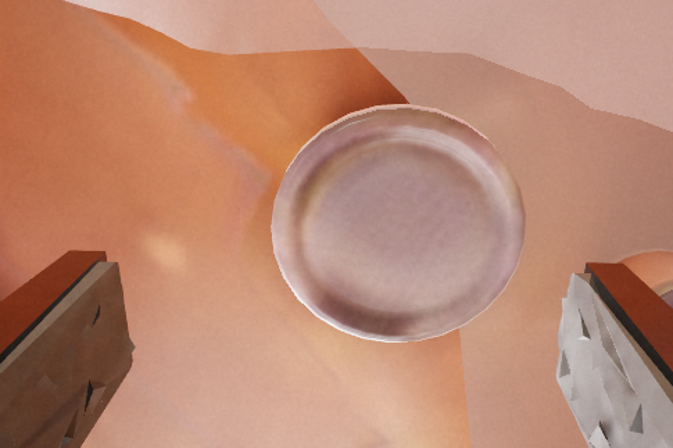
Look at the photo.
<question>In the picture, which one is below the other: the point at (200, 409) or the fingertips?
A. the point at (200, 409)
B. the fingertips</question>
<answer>A</answer>
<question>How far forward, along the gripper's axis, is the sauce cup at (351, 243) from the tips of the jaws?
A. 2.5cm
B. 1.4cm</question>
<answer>A</answer>
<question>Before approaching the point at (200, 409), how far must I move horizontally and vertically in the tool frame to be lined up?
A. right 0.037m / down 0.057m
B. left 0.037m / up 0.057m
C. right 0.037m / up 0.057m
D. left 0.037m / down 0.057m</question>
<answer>D</answer>
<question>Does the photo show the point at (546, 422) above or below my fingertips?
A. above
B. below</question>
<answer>B</answer>
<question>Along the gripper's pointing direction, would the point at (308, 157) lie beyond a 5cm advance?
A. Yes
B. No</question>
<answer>B</answer>
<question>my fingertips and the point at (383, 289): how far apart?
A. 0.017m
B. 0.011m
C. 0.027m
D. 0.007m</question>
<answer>C</answer>
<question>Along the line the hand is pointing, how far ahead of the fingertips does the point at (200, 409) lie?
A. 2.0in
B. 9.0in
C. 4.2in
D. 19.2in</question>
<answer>A</answer>
